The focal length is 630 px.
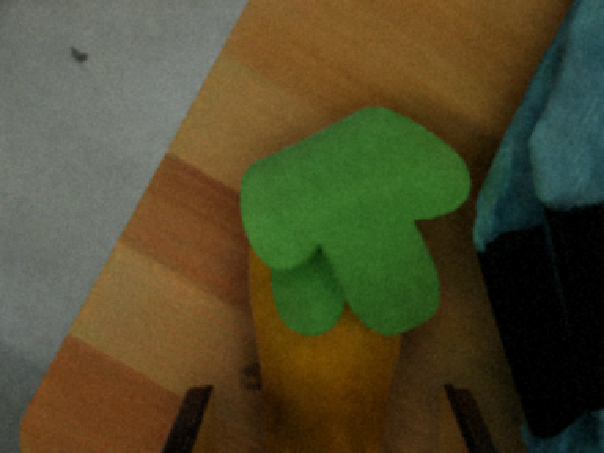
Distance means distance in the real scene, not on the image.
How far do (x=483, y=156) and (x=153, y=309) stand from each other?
0.337 feet

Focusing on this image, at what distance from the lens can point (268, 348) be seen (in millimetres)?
157

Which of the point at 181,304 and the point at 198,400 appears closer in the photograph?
the point at 198,400

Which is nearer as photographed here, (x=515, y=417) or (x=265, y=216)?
(x=265, y=216)

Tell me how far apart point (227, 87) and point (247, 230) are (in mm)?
51

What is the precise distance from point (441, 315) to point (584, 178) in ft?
0.183

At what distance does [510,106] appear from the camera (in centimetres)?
17.0

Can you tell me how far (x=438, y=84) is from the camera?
170 mm

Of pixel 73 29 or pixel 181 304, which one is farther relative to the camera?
pixel 73 29

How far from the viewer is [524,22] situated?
167mm

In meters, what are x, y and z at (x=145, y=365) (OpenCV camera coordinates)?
(-0.045, 0.040, 0.183)

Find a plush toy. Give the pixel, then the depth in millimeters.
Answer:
[305,217], 138 millimeters

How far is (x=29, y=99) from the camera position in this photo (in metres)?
0.755

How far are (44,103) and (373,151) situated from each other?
0.709 m

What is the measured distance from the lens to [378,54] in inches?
6.69

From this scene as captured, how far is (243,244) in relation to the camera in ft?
0.582

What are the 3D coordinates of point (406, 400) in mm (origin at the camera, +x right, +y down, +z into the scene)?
(30, 50, 180)

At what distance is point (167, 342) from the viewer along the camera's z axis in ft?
0.595
